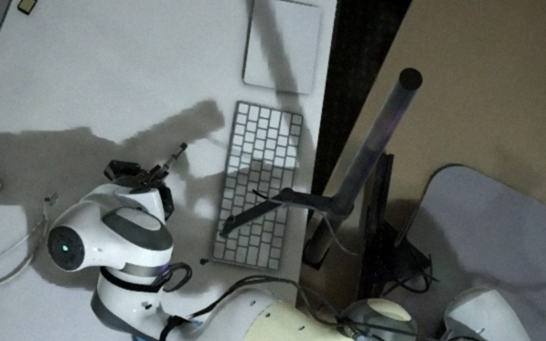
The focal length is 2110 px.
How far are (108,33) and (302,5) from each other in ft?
1.102

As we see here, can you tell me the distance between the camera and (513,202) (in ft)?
12.284

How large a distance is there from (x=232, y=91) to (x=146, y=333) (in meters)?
0.565

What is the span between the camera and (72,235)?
3.104 metres

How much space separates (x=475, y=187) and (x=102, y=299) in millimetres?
860

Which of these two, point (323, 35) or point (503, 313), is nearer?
point (503, 313)

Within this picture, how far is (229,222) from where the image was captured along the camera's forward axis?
3.291 metres

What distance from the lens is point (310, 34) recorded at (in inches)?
141.39

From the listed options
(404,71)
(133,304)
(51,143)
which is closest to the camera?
(404,71)

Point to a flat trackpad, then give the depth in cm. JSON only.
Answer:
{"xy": [272, 45], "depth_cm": 357.2}

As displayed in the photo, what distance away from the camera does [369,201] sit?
12.211ft

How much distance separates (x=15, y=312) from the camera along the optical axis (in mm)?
3376

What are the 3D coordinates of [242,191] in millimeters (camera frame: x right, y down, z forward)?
(-50, 35, 3484)

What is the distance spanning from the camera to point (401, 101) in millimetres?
2869

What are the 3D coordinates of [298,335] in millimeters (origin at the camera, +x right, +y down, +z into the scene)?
(36, 233, 2964)

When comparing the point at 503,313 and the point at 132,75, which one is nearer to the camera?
the point at 503,313

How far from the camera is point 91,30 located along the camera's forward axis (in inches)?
139.64

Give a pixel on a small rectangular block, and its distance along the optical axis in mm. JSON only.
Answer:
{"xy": [26, 6], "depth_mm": 3541}

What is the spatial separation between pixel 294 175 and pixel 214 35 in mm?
280
